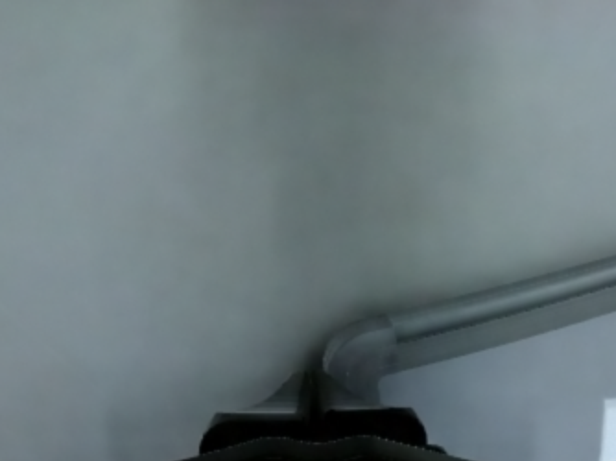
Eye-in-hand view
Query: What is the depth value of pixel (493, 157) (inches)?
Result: 7.1 inches
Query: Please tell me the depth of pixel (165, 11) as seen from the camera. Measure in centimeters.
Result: 17.2 centimeters
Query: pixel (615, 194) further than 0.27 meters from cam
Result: no
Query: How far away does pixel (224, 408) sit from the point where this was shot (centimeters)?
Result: 18.7 centimeters
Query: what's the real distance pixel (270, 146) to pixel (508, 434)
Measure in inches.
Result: 5.5 inches
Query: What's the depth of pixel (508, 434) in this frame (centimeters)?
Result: 17.4 centimeters
